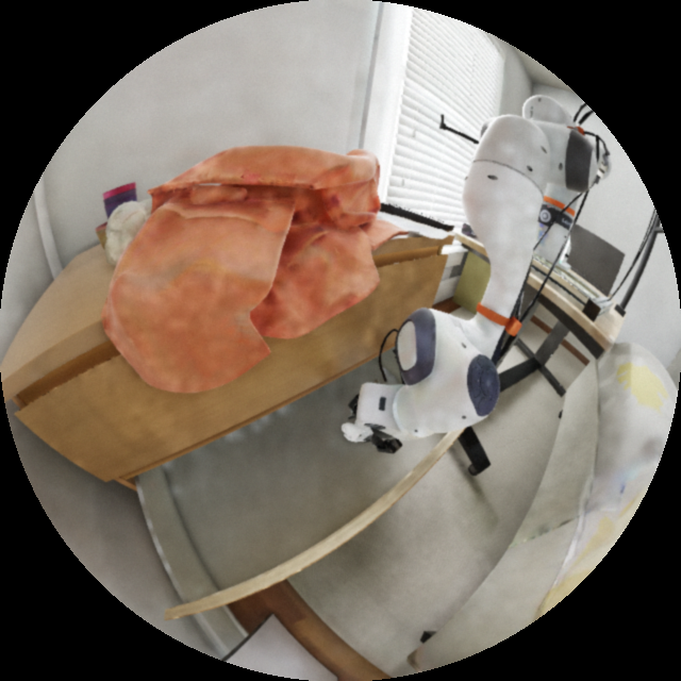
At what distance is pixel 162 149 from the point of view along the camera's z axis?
32.5 centimetres

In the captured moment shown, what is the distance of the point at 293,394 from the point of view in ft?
1.297

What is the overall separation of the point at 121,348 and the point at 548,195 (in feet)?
2.746

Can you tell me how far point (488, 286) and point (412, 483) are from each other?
0.336m

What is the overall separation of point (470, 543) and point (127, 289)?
106.3 cm

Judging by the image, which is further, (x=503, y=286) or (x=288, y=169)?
(x=503, y=286)

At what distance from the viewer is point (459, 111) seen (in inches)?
24.94

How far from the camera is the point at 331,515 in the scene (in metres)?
0.401

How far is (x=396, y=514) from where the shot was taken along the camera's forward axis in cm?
64.1

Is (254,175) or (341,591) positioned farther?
(341,591)

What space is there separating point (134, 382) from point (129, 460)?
0.556 ft

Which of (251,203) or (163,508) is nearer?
(251,203)

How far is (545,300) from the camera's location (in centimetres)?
44.3

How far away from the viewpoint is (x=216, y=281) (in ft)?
0.449

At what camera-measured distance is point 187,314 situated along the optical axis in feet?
0.460

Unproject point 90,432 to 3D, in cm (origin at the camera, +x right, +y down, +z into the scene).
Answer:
(-31.6, 11.6, 15.9)

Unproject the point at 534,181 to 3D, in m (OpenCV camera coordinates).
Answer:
(0.223, -0.182, 0.159)
